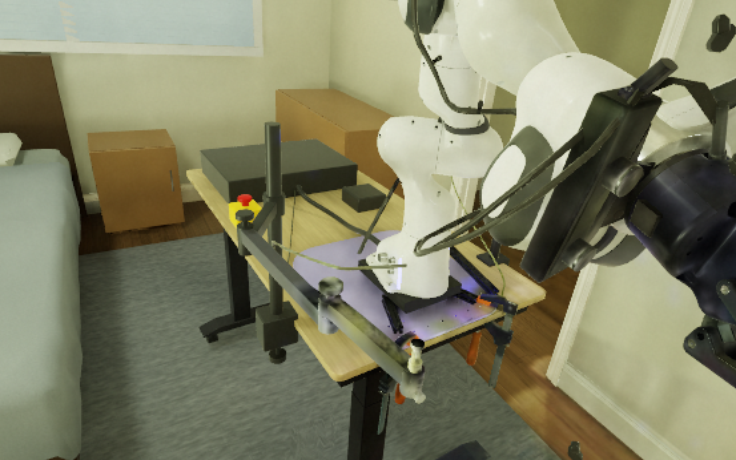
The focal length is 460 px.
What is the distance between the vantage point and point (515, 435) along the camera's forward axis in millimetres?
1735

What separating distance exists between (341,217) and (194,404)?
0.951 metres

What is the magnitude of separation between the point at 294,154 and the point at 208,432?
106.2 centimetres

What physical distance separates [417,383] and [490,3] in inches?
15.97

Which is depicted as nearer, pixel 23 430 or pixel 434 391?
pixel 23 430

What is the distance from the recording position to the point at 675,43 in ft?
4.460

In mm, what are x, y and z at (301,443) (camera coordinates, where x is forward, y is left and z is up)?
(1648, 237, -766)

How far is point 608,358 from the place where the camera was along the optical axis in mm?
1746

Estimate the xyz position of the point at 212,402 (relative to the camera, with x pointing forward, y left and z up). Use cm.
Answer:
(178.7, 60.0, -66.6)

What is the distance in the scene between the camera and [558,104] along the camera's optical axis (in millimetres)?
374

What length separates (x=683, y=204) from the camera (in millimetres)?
272

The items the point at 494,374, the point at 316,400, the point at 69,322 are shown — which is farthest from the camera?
the point at 316,400

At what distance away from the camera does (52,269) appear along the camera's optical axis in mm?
1585

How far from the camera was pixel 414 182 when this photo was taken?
941mm

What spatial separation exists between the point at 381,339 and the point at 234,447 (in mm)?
1385

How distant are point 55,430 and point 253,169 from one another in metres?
0.915

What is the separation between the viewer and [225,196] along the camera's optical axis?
1.538 m

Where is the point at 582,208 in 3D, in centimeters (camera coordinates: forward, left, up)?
(27.6, -13.0, 1.3)

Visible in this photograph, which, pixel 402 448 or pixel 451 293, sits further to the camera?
pixel 402 448

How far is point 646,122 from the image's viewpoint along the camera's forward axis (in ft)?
0.832

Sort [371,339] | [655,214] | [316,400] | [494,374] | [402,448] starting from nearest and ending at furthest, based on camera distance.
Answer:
1. [655,214]
2. [371,339]
3. [494,374]
4. [402,448]
5. [316,400]

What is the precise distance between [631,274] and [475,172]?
1.040 m

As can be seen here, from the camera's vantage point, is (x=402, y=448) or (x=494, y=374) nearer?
(x=494, y=374)
